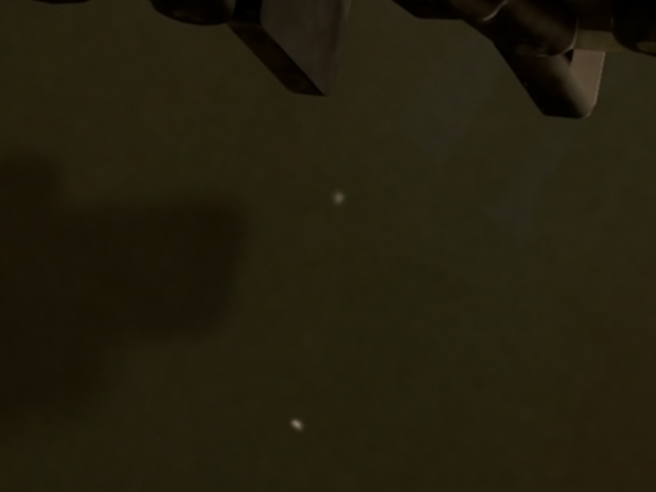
### So which is further, the spot at 535,85 or the spot at 346,457?
spot at 346,457

### How far from the spot at 324,207 is the spot at 535,85, in centimeters? Digits only.
11.4

### Give me the depth of the spot at 446,460. Give it in centimeters. Digits only.
57.8

### If you stretched a string from the spot at 444,381 straight to the spot at 201,424, how long would it be, in centimeters? Digits only.
4.2

### Is the spot at 298,471 less than 40 centimeters from the camera?
no

### Please tell me the depth of the spot at 324,207 as seen from the camera. Give it in centimeters. Digits only.
58.5

### Tell me how far it is between the spot at 346,457 and the spot at 446,460. Give it in centimeters. Digits only.
1.7

